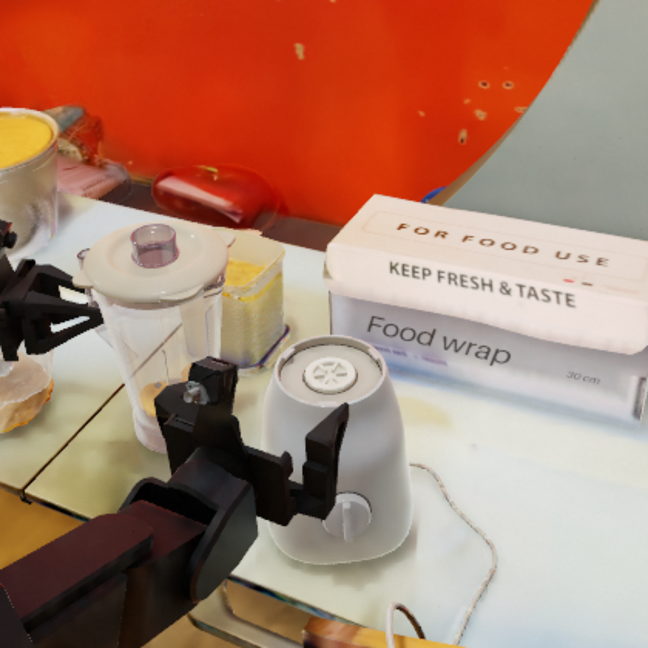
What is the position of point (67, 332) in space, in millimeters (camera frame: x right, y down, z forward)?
(-263, 9, 984)

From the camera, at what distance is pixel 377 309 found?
42.28 inches

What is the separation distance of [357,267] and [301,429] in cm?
25.5

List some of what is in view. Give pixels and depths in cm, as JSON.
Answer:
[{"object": "blender lid", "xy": [182, 278], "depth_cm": 87.4}, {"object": "white cling wrap box", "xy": [522, 321], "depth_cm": 97.5}]

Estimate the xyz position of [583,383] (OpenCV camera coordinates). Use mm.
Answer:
(268, 60, 1018)

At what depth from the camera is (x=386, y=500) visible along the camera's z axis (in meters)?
0.859

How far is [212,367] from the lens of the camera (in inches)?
25.57

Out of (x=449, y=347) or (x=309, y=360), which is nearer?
(x=309, y=360)

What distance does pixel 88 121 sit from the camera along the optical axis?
8.495ft

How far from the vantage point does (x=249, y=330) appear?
42.64 inches

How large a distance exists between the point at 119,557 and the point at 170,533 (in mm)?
67

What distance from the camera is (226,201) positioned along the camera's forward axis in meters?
2.300

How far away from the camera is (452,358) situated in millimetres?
1070

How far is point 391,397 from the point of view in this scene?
0.859 m

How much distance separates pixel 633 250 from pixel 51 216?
2.555 ft

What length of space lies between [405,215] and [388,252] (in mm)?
95

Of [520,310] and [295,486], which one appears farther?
[520,310]

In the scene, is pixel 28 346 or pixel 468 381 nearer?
pixel 28 346
